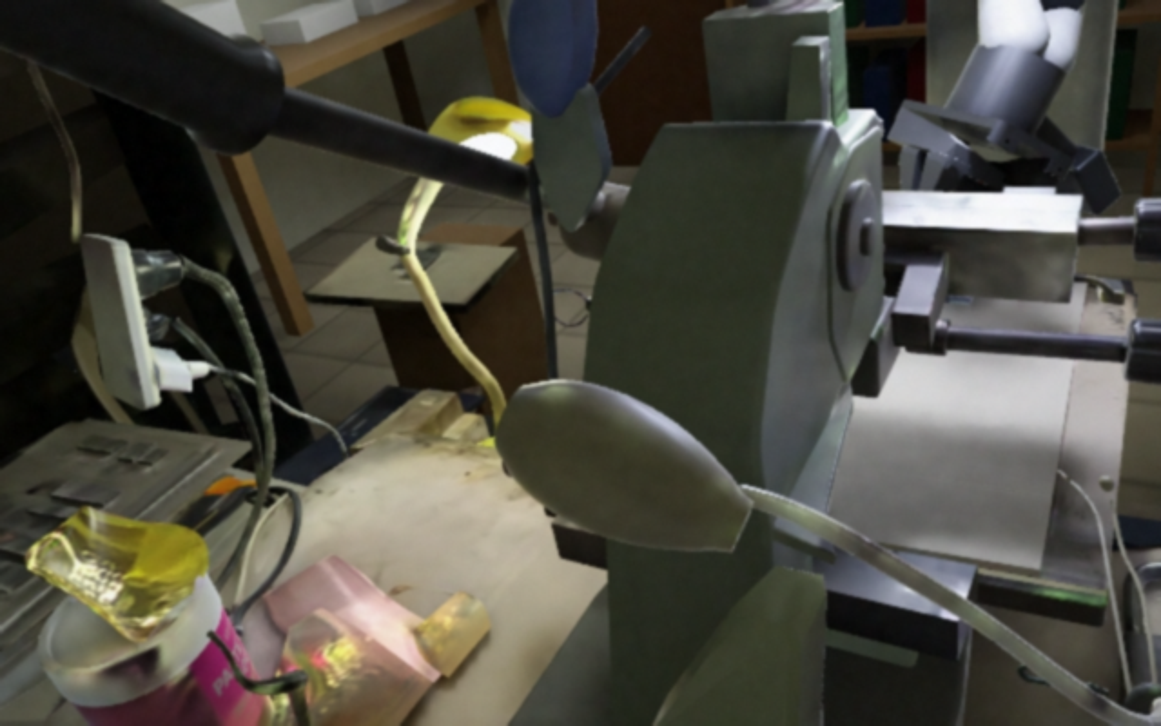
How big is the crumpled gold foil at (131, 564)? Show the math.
Actual size: about 8.3 cm
Edges: (67, 519), (183, 600)
Size in pixels = sqrt((183 - 67)^2 + (600 - 519)^2) = 141 px
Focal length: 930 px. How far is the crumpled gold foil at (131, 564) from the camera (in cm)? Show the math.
Depth = focal length * actual size / size in pixels = 930 * 8.3 / 141 = 54.7 cm
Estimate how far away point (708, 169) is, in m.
0.380
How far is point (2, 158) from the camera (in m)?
1.210
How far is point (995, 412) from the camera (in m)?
0.577
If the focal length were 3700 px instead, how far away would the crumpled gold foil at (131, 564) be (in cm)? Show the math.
Depth = focal length * actual size / size in pixels = 3700 * 8.3 / 141 = 217.8 cm
